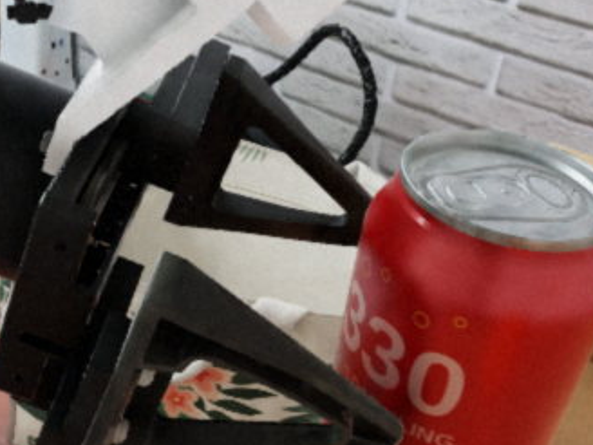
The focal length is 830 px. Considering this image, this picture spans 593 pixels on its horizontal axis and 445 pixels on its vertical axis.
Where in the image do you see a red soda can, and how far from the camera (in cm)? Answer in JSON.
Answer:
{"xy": [467, 259], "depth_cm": 19.3}

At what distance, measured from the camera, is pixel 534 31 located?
32.49 inches

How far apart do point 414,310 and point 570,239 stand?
3.9cm

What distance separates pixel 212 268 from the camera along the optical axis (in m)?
0.666

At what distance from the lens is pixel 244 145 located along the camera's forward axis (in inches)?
24.27

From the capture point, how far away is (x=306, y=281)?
638 millimetres

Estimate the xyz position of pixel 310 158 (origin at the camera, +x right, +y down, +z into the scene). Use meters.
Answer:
(0.004, -0.021, 0.278)

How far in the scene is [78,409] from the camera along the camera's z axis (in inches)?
7.25

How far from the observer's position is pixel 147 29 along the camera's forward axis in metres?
0.204

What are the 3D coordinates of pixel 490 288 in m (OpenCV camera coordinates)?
(0.044, 0.015, 0.192)

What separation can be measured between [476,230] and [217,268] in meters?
0.487

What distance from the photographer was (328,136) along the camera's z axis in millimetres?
1015

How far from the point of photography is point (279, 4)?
0.184 metres
